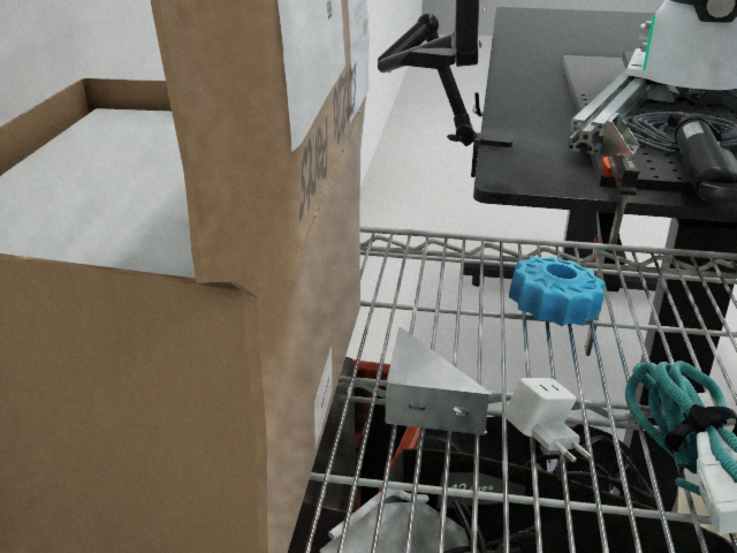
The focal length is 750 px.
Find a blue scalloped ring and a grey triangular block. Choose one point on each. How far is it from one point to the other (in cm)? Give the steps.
Blue scalloped ring: pixel (532, 292), depth ≈ 66.8 cm
Grey triangular block: pixel (409, 396), depth ≈ 54.3 cm
Difference across the image ≈ 13.7 cm
Depth difference = 66.8 − 54.3 = 12.5 cm
Distance = √(difference across the image² + depth difference²) = √(13.7² + 12.5²) = 18.5 cm
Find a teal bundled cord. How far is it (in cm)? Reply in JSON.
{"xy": [721, 448], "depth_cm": 46.4}
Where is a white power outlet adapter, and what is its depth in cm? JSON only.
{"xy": [524, 409], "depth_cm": 53.2}
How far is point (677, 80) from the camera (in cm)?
102.4
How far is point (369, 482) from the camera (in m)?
0.51
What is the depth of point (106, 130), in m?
0.56
